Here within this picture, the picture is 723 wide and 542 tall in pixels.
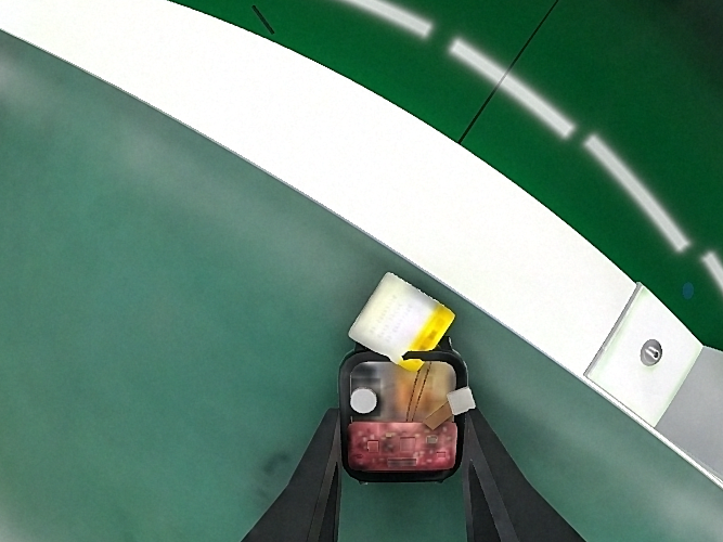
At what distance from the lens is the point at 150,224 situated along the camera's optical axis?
128mm

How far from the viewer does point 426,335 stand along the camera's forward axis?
10.6 centimetres

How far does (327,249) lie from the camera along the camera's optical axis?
0.410ft

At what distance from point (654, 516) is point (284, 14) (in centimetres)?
25.9

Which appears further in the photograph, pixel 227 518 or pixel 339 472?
pixel 227 518

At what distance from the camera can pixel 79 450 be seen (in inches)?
5.31

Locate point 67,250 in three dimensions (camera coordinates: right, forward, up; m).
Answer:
(-0.118, 0.131, 0.011)

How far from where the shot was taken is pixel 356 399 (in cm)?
10.9

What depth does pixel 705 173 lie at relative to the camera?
11.7 cm

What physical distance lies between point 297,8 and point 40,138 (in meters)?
0.121

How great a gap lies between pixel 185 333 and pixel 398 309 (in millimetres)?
76

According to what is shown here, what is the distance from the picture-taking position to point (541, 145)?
122mm

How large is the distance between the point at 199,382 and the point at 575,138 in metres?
0.156

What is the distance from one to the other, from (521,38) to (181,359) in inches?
6.56

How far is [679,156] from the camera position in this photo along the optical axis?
0.118 metres

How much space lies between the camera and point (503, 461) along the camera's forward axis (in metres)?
0.080

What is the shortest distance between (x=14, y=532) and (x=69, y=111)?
245 mm

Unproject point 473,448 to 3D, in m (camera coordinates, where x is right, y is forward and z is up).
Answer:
(0.029, 0.094, -0.046)

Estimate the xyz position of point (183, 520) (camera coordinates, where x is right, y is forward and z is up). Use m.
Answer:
(-0.077, 0.133, -0.102)

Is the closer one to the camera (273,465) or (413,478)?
(413,478)
